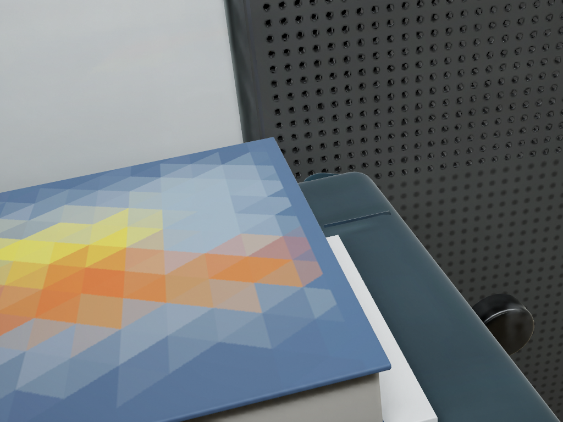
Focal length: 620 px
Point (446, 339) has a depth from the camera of twenty-six centimetres.
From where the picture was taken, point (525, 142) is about forty-six centimetres away.
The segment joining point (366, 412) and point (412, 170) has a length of twenty-eight centimetres.
